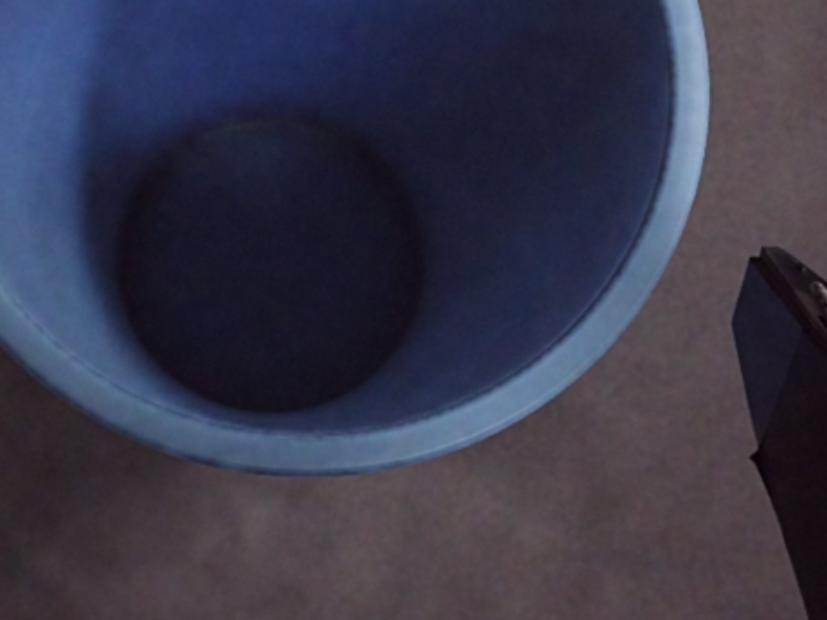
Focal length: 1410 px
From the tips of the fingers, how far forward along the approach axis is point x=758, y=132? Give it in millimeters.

106

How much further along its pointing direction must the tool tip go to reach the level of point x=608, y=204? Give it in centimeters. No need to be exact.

2

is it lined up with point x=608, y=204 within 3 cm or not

No

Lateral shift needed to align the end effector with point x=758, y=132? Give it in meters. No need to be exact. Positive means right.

0.09

